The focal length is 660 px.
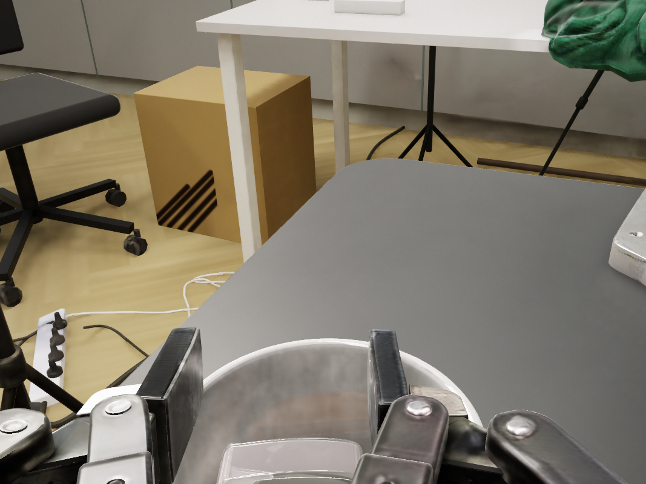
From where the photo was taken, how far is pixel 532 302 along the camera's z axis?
0.439 meters

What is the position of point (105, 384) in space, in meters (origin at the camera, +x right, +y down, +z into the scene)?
(-0.500, 0.327, 1.517)

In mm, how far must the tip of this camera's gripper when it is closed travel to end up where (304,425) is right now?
50

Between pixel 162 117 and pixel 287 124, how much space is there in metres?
0.374

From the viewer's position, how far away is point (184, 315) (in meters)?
1.742

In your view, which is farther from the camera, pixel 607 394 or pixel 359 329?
pixel 359 329

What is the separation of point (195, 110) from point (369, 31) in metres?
0.744

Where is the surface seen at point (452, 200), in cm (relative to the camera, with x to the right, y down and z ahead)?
(11.4, -3.6, 57.7)

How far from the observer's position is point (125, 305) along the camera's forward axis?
179.5cm

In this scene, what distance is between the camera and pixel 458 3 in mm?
1539

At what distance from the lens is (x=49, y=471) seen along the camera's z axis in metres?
0.125

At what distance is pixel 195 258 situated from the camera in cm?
200.0

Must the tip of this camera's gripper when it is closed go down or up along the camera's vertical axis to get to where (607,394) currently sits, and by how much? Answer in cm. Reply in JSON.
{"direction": "down", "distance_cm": 5.2}

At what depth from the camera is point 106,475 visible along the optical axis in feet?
0.340

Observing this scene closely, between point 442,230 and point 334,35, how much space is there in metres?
0.930

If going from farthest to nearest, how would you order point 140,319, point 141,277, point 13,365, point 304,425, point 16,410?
point 141,277
point 140,319
point 13,365
point 304,425
point 16,410

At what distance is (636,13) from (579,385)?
0.925 meters

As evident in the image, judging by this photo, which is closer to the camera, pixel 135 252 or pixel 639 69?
pixel 639 69

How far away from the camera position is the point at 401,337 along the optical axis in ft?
1.353

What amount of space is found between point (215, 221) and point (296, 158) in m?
0.325

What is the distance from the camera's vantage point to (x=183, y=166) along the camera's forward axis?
2.028 metres

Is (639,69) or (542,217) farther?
(639,69)

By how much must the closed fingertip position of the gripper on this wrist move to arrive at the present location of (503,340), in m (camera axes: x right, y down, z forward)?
(0.121, 0.029, 0.226)

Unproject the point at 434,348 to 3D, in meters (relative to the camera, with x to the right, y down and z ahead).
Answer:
(0.068, 0.065, 0.401)

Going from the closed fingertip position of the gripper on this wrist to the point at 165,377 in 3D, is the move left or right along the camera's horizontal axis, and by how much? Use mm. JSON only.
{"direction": "left", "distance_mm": 25}

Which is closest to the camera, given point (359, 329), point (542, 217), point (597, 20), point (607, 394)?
point (607, 394)

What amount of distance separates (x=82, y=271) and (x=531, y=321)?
69.24 inches
